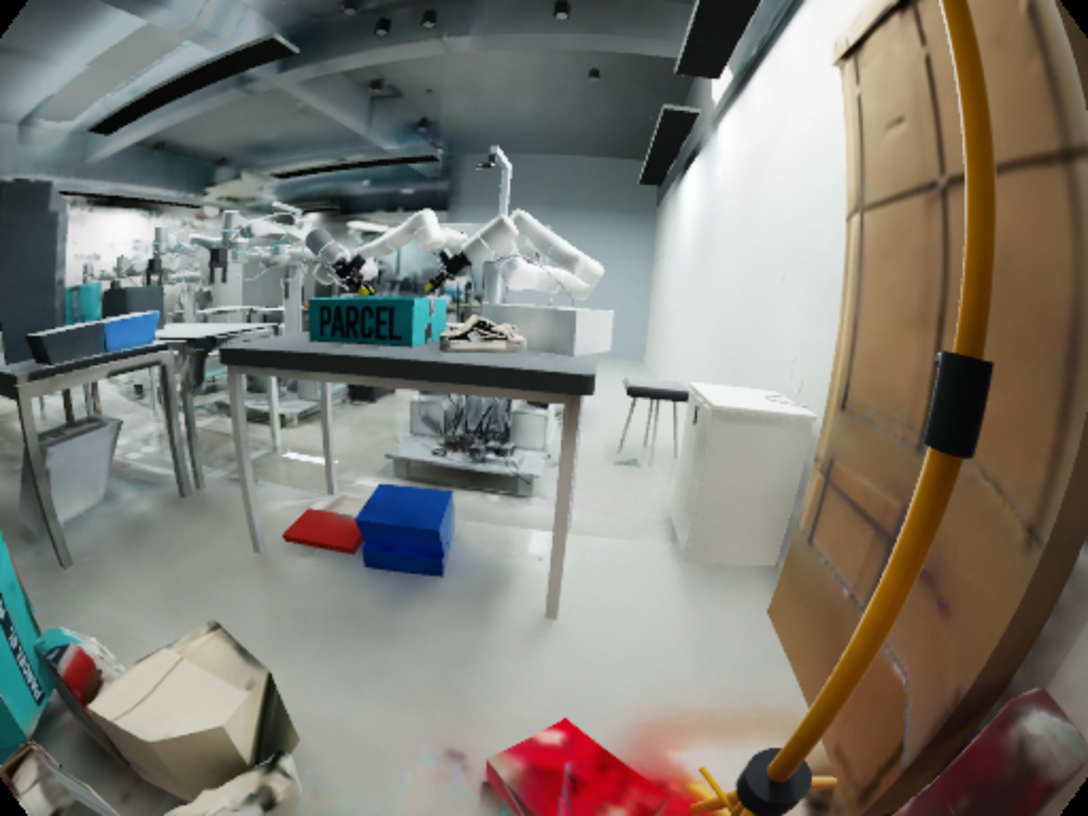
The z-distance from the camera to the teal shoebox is 1.35 metres.
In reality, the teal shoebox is 0.15 metres wide.
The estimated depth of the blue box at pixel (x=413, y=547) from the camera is 1.46 metres.
